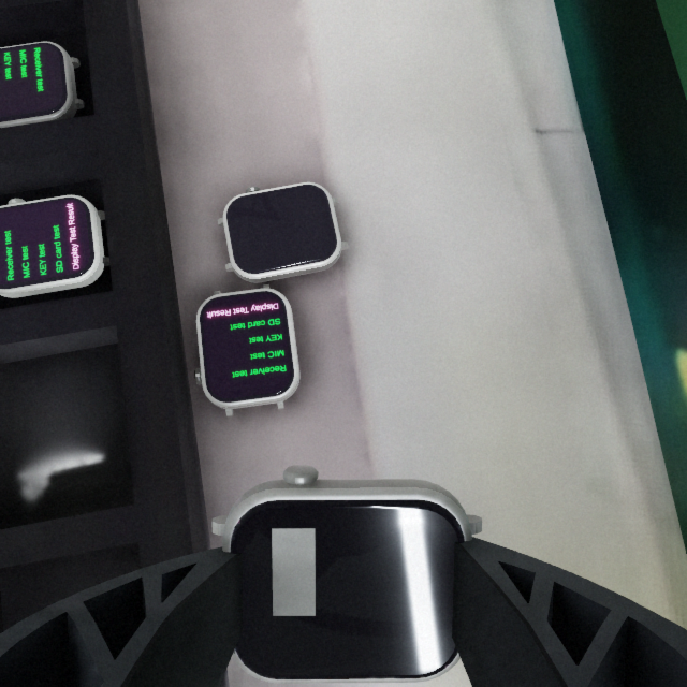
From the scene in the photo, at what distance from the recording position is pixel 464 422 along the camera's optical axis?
0.25 m

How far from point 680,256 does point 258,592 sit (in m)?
0.25

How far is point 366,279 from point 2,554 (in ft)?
0.53

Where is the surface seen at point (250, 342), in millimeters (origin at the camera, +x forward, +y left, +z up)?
(240, 35, 0)

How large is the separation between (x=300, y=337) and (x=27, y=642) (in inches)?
7.18

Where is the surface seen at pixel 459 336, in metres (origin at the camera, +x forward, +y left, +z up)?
(0.255, -0.047, 0.003)

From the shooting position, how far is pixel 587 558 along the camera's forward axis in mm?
237

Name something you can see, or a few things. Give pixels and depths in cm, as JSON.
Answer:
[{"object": "dark-screened watch", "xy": [281, 244], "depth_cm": 24.9}]

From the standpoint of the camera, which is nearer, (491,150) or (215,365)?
(215,365)

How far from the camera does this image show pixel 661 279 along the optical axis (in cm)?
27.7

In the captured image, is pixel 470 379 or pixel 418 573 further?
pixel 470 379

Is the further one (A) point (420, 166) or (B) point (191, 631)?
(A) point (420, 166)

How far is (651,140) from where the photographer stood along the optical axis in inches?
11.50

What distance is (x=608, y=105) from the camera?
29.6cm

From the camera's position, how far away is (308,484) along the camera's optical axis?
0.372ft

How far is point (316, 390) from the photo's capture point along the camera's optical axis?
0.25 meters

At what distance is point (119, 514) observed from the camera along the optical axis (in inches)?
8.23

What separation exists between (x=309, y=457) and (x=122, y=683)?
0.18m
